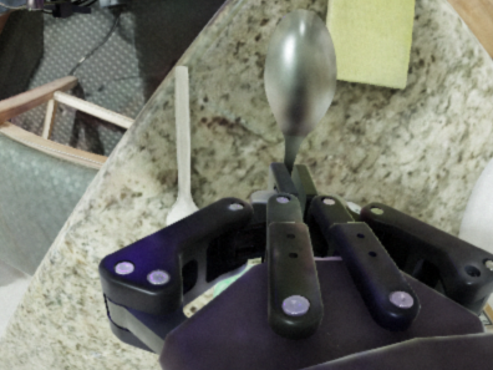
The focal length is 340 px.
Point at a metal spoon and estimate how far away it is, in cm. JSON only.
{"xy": [294, 69], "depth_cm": 13.5}
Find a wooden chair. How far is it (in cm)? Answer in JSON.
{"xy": [36, 208], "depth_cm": 72.3}
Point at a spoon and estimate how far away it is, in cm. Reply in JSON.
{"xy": [182, 136], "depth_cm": 29.1}
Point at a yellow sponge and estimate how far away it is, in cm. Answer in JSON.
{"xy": [384, 21], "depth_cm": 22.8}
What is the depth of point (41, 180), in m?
0.715
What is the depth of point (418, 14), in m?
0.241
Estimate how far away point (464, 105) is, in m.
0.258
